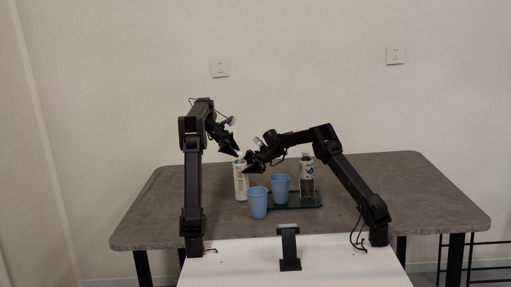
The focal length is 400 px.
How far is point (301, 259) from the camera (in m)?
1.27
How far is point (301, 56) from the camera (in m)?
1.99
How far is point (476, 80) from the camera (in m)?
2.00
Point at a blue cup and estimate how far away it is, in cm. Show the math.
Location: (282, 194)
Endpoints: (279, 173), (279, 204)
Span in pixels = 204 - 173 = 31 px
Physical span ≈ 12.7 cm
Distance from the camera = focal length * physical span / span in pixels = 400 * 12.7 / 31 = 163.9 cm
